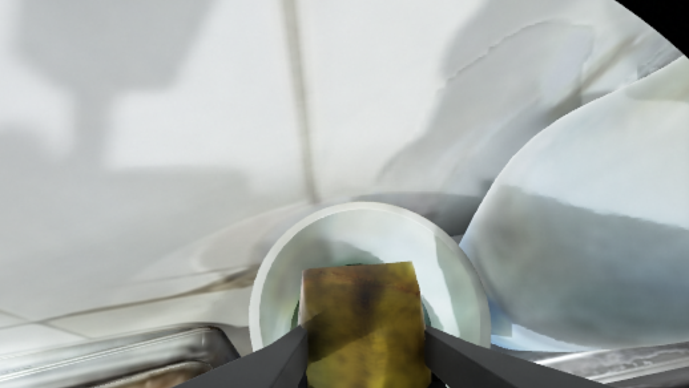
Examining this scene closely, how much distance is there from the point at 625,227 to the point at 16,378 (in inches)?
20.36

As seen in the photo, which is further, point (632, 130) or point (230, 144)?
point (230, 144)

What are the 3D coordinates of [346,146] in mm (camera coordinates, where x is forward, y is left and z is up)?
(177, -1, 23)

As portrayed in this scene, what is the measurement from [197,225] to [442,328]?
0.15 metres

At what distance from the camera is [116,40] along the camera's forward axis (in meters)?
0.11

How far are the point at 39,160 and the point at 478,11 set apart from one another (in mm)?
181

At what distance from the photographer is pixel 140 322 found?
0.35 m

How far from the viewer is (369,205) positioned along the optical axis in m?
0.20

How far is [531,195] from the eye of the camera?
138 millimetres

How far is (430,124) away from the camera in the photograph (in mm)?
174

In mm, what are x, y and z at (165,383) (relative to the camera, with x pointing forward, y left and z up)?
(368, 183, -193)

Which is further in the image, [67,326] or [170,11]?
[67,326]

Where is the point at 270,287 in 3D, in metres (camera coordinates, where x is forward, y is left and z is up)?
(0.186, 0.038, -0.048)

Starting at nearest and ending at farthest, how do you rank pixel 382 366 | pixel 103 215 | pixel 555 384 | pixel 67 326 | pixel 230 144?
1. pixel 555 384
2. pixel 382 366
3. pixel 230 144
4. pixel 103 215
5. pixel 67 326

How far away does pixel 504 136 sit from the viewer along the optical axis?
0.19 m

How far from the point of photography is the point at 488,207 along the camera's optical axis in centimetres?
17.0

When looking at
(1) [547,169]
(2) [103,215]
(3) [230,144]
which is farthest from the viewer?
(2) [103,215]

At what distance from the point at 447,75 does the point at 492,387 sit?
0.12 meters

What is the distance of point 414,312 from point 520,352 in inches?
7.02

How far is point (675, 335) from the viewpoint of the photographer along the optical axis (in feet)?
0.42

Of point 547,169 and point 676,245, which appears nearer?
point 676,245

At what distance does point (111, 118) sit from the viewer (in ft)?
0.45

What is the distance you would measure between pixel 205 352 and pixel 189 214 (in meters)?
0.24
